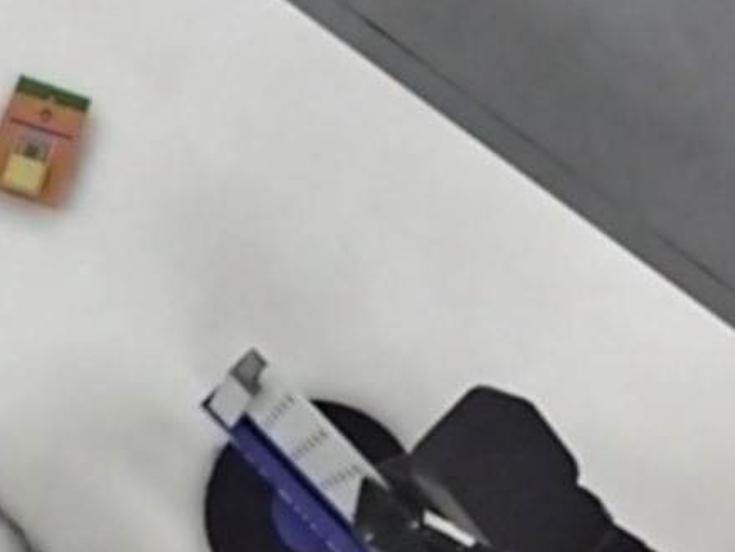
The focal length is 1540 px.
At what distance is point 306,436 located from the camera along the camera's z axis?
2.802 ft

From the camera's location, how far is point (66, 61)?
1087 mm

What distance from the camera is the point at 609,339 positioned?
3.646ft

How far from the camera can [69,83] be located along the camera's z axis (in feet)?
3.56

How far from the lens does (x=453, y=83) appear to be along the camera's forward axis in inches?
78.30

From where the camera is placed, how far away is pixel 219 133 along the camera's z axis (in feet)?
3.59

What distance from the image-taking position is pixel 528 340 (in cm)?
110.1

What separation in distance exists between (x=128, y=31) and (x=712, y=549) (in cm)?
54.8

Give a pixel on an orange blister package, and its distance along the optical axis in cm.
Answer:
(36, 167), 104.1 cm

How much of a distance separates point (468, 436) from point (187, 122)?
1.871 feet

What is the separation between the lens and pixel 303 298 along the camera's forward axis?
1081 mm

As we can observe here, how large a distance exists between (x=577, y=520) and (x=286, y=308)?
1.653 ft

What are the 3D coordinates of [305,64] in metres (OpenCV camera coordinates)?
(-0.045, -0.154, 1.116)

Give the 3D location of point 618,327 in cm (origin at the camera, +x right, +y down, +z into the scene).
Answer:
(17.7, 3.6, 111.4)
